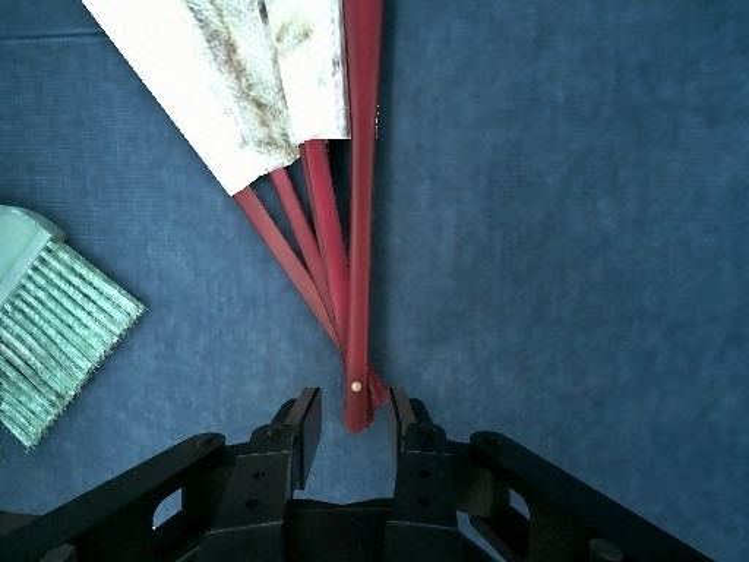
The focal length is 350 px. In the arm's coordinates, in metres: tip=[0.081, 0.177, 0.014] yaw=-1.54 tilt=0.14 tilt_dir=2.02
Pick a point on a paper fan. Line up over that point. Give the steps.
Paper fan: at (193, 54)
Spot straight below the gripper: (360, 398)
Error right in the picture: about -0.086 m
Error up in the picture: about 0.164 m
Picture right, in the arm's axes = (cos(yaw), sin(yaw)) = (cos(-1.54), sin(-1.54)) = (0.031, -1.000)
Picture up, in the arm's axes = (-sin(yaw), cos(yaw)) = (1.000, 0.031)
Move = error right * picture right + error up * picture up = -0.086 * (0.031, -1.000) + 0.164 * (1.000, 0.031) = (0.161, 0.091) m
Target = tip + move = (0.081, 0.177) + (0.161, 0.091) = (0.242, 0.268) m
Length of the move = sqrt(0.161^2 + 0.091^2) = 0.185 m
Lined up to begin with (within 0.02 m)? 0.185 >= 0.02, so no
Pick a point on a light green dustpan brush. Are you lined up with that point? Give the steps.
Light green dustpan brush: at (40, 379)
Spot straight below the gripper: (360, 398)
Error right in the picture: about -0.195 m
Error up in the picture: about -0.010 m (measured parallel to the ground, though from here the point appears above the landing spot)
Picture right, in the arm's axes = (cos(yaw), sin(yaw)) = (cos(-1.54), sin(-1.54)) = (0.031, -1.000)
Picture up, in the arm's axes = (-sin(yaw), cos(yaw)) = (1.000, 0.031)
Move = error right * picture right + error up * picture up = -0.195 * (0.031, -1.000) + (-0.010) * (1.000, 0.031) = (-0.016, 0.195) m
Target = tip + move = (0.081, 0.177) + (-0.016, 0.195) = (0.065, 0.372) m
Length of the move = sqrt((-0.016)^2 + 0.195^2) = 0.196 m
Lined up (within 0.02 m)? 0.196 >= 0.02, so no
